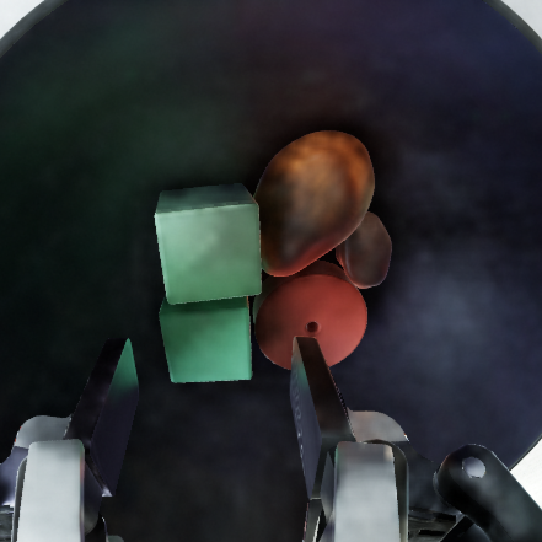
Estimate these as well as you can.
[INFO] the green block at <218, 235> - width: 25 mm
